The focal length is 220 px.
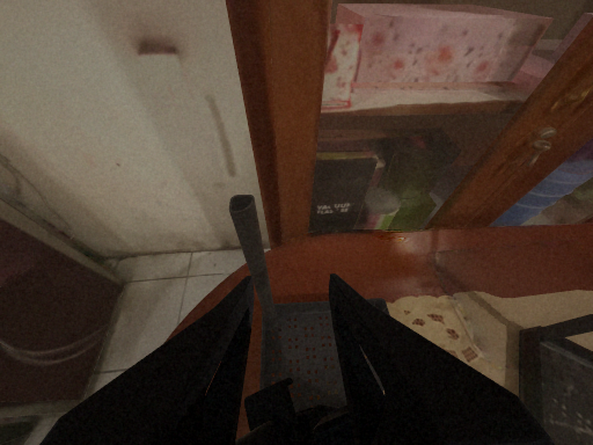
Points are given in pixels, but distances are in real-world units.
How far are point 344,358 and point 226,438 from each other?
0.05 metres

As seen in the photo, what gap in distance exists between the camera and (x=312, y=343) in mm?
289

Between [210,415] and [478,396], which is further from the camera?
[210,415]

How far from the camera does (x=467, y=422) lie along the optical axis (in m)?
0.04

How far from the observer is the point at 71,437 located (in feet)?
0.11

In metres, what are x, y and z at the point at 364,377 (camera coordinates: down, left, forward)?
(0.059, -0.026, 0.085)

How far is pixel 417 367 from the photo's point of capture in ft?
0.16

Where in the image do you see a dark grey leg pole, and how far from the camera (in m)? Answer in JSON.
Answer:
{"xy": [248, 221], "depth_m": 0.130}

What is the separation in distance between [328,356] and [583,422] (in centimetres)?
32.1

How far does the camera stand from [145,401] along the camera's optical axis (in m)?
0.04

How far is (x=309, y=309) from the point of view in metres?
0.31

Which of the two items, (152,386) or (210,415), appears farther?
(210,415)

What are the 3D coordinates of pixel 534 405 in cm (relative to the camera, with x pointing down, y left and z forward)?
(21.8, -28.5, 26.6)

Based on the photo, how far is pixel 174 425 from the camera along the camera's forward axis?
4.0cm

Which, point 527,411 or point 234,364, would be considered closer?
point 527,411

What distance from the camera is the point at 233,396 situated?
0.08 m

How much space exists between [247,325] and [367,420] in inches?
2.19

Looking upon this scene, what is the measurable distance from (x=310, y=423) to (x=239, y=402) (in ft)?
0.46
